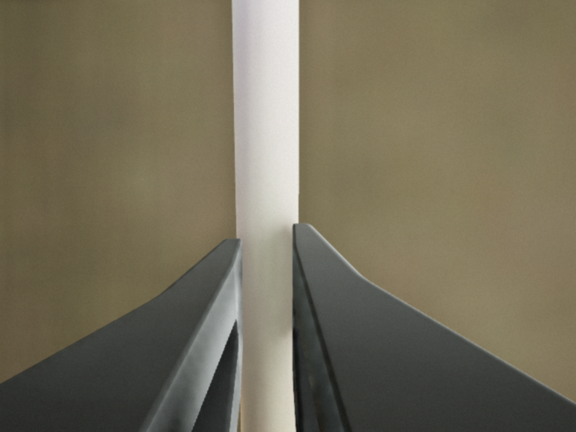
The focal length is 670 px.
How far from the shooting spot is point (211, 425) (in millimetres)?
96

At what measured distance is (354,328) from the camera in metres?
0.061

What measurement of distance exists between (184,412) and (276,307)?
0.163 ft

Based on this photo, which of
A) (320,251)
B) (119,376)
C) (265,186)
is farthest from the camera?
(265,186)

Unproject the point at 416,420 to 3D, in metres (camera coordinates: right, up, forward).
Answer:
(0.009, -0.014, 0.044)

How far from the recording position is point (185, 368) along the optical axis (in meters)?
0.063

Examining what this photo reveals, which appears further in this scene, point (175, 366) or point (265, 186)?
point (265, 186)

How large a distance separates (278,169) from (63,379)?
0.199 feet

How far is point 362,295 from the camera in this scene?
0.071m

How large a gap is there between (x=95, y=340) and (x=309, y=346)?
0.022 metres

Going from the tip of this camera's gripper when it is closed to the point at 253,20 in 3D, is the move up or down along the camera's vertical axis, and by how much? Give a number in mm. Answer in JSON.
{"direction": "up", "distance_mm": 40}

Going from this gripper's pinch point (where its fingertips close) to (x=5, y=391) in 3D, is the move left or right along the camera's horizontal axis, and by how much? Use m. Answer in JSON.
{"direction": "left", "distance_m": 0.020}

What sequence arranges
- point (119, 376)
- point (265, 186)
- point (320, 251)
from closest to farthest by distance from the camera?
point (119, 376), point (320, 251), point (265, 186)

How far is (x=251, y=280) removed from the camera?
0.367ft

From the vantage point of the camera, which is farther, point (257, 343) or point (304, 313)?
point (257, 343)

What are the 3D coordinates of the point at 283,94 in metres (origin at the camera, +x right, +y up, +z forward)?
(-0.001, 0.020, 0.111)

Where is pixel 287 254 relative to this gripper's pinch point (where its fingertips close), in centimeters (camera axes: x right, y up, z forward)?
(0.4, 0.2, -0.3)

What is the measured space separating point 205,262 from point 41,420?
0.047m

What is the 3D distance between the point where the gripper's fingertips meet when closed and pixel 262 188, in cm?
1.4

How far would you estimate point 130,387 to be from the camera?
5.5 centimetres

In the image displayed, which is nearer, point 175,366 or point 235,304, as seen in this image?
point 175,366

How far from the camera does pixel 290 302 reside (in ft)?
0.371

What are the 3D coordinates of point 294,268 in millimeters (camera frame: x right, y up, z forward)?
(1, -7, 93)

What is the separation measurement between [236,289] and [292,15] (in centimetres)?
4.7

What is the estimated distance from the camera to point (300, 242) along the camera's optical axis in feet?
0.313

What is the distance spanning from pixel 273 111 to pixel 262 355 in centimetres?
4.1

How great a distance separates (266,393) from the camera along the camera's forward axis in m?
0.112
